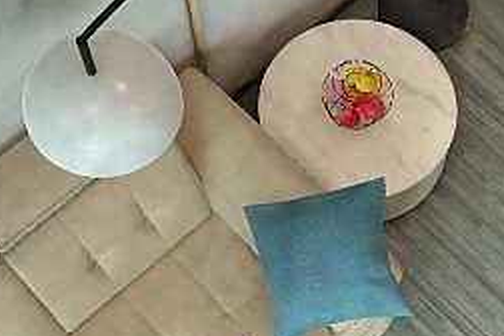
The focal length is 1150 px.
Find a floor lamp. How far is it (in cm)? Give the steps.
Pixel: (87, 117)
Edges: (24, 112), (169, 64)
Apparent span = √((169 − 24)² + (112 − 64)²) = 153 px
Real span ≈ 35.8 cm
Depth = focal length × real span ÷ apparent span = 1150 × 35.8 ÷ 153 = 269.1 cm
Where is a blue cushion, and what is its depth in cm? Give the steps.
Pixel: (309, 269)
Edges: (314, 194), (344, 321)
Apparent span = √((344 − 314)² + (321 − 194)²) = 130 px
Real span ≈ 38.9 cm
Depth = focal length × real span ÷ apparent span = 1150 × 38.9 ÷ 130 = 344.1 cm
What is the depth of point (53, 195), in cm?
322.5
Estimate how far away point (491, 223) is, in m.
4.151
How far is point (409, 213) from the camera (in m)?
4.135
